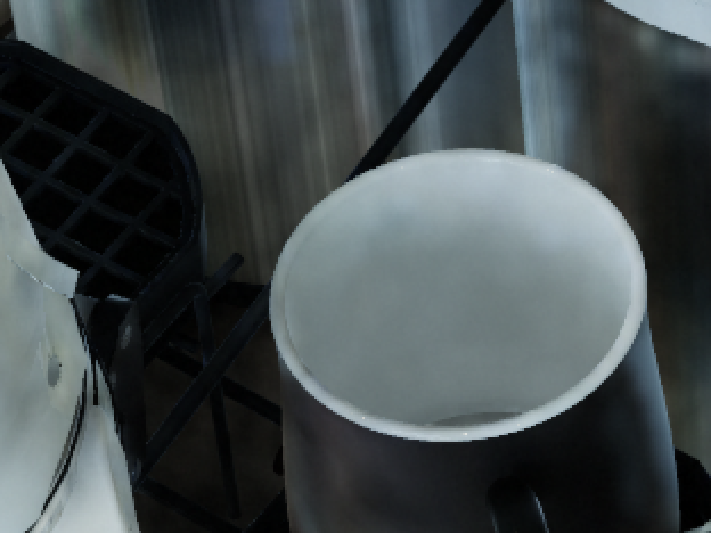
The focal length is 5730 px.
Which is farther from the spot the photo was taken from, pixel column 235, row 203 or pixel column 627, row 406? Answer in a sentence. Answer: Of the two, pixel column 235, row 203 and pixel column 627, row 406, the farther is pixel column 235, row 203.
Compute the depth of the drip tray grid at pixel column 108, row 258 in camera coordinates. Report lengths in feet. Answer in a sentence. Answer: Looking through the camera, the drip tray grid at pixel column 108, row 258 is about 4.5 feet away.
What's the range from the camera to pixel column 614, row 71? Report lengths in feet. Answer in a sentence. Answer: Measured from the camera, pixel column 614, row 71 is 4.1 feet away.
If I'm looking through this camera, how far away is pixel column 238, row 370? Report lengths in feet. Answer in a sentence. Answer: Relative to the camera, pixel column 238, row 370 sits at a depth of 4.9 feet.
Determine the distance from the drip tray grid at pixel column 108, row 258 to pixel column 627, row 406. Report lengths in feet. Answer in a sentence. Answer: The segment joining the drip tray grid at pixel column 108, row 258 and pixel column 627, row 406 has a length of 0.6 feet.
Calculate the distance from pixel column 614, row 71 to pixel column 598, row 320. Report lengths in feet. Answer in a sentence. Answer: Taking depth into account, pixel column 614, row 71 and pixel column 598, row 320 are 0.2 feet apart.
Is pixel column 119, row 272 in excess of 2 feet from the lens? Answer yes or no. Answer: Yes
